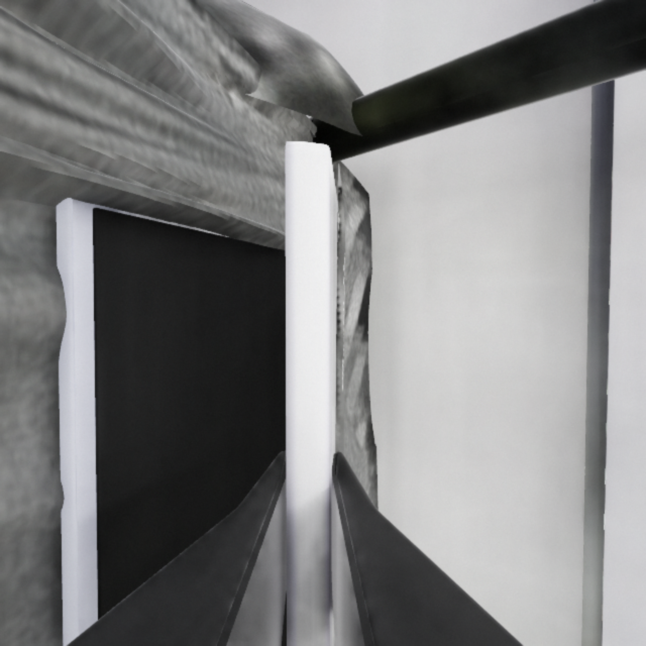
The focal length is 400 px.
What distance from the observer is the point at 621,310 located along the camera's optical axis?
198mm

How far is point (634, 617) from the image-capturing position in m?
0.205

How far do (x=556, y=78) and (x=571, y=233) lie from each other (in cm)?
8.9

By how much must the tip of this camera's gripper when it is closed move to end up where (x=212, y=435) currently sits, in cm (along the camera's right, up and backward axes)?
(-3.6, -0.1, -3.8)

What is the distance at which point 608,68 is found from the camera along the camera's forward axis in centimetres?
13.8

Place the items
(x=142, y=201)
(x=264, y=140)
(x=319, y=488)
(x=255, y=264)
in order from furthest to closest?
(x=264, y=140) > (x=255, y=264) > (x=142, y=201) > (x=319, y=488)

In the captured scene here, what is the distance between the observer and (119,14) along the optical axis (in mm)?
104

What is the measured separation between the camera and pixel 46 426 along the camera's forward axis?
103mm

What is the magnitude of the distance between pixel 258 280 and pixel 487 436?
0.566 feet

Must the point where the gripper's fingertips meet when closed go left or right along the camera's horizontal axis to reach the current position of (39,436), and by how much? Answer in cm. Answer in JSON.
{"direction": "left", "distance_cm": 7.0}

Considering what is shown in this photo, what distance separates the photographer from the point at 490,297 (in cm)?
23.3

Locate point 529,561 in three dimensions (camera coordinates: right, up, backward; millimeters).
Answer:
(121, -140, -234)

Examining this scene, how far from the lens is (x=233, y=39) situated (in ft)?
0.518

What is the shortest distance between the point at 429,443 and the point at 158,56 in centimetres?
24.2

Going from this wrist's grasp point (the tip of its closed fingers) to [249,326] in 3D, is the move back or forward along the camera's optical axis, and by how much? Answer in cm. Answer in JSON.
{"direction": "forward", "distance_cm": 5.3}

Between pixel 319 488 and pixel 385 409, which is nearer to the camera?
pixel 319 488

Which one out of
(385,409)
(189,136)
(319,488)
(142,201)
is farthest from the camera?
(385,409)

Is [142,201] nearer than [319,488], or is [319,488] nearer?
[319,488]

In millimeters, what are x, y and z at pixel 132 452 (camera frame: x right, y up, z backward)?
(-53, -36, -112)

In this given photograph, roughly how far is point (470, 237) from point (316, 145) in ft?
0.593

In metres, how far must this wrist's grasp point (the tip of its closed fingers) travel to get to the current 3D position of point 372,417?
0.187

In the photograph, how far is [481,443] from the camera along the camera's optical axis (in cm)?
24.2

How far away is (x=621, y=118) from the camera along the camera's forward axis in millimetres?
192

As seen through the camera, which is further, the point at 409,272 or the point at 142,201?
the point at 409,272

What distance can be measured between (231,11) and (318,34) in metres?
0.123

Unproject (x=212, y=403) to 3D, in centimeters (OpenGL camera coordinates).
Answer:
(-3.8, -2.7, -13.6)

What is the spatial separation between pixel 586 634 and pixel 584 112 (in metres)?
0.279
